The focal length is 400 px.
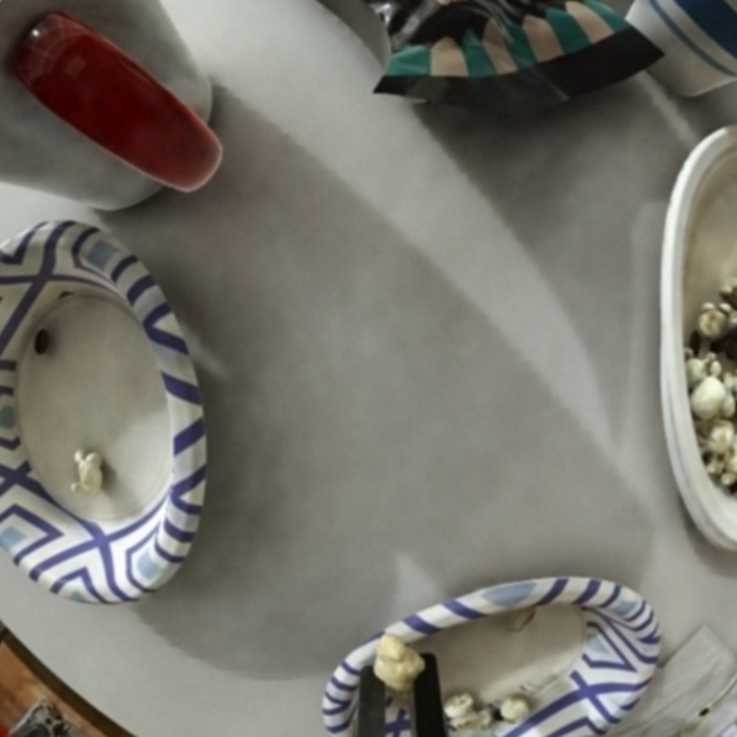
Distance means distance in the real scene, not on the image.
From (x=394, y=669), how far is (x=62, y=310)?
0.601ft

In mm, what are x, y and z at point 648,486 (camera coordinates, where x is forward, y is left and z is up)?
(139, -123, -50)

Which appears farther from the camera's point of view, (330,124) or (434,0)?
(330,124)

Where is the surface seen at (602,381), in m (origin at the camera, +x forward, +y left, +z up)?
(0.135, -0.090, -0.004)

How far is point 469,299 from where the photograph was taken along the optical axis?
0.14 meters

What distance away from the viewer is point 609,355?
0.441ft

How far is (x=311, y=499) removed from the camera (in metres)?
0.14

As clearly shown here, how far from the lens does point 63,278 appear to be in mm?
123

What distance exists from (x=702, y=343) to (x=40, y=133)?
0.790ft

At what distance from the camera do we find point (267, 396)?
140mm

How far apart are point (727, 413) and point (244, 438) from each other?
206mm

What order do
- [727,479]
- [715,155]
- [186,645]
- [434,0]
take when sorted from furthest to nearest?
[186,645], [727,479], [715,155], [434,0]

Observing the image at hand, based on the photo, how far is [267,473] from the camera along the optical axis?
0.14m

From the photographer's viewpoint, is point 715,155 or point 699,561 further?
point 699,561

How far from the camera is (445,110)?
128mm

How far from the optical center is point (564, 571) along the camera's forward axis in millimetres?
143

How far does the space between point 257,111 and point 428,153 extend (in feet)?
0.23
